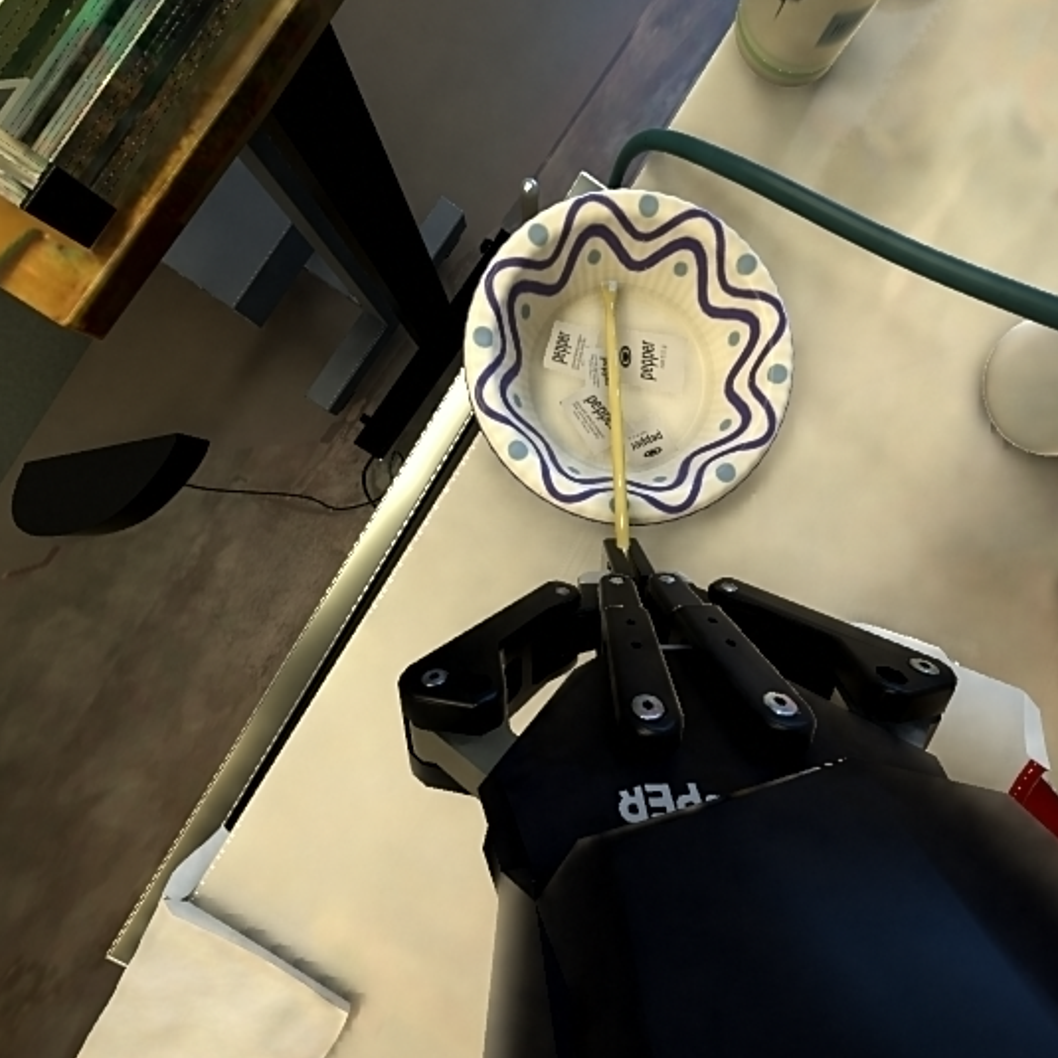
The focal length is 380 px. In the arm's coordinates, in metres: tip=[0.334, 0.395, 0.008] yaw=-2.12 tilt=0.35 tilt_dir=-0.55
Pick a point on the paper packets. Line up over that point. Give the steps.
Paper packets: at (588, 362)
Where the gripper would land: (605, 553)
Gap right in the picture ≈ -0.011 m
Gap up in the picture ≈ 0.099 m
Picture right, in the arm's axes = (cos(yaw), sin(yaw)) = (cos(-2.12), sin(-2.12)) = (-0.522, -0.853)
Picture up, in the arm's axes = (-sin(yaw), cos(yaw)) = (0.853, -0.522)
Move = gap right * picture right + gap up * picture up = -0.011 * (-0.522, -0.853) + 0.099 * (0.853, -0.522) = (0.090, -0.042) m
New position = tip + move = (0.334, 0.395) + (0.090, -0.042) = (0.424, 0.353) m
Length of the move = sqrt(0.090^2 + (-0.042)^2) = 0.099 m
Lined up before moving (within 0.02 m)? 0.099 >= 0.02, so no
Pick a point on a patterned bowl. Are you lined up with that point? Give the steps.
Patterned bowl: at (637, 250)
Where the gripper would land: (605, 553)
Gap right in the picture ≈ 0.010 m
Gap up in the picture ≈ 0.147 m
Picture right, in the arm's axes = (cos(yaw), sin(yaw)) = (cos(-2.12), sin(-2.12)) = (-0.522, -0.853)
Picture up, in the arm's axes = (-sin(yaw), cos(yaw)) = (0.853, -0.522)
Move = gap right * picture right + gap up * picture up = 0.010 * (-0.522, -0.853) + 0.147 * (0.853, -0.522) = (0.120, -0.085) m
New position = tip + move = (0.334, 0.395) + (0.120, -0.085) = (0.454, 0.310) m
Length of the move = sqrt(0.120^2 + (-0.085)^2) = 0.147 m
Lined up (within 0.02 m)? 0.147 >= 0.02, so no
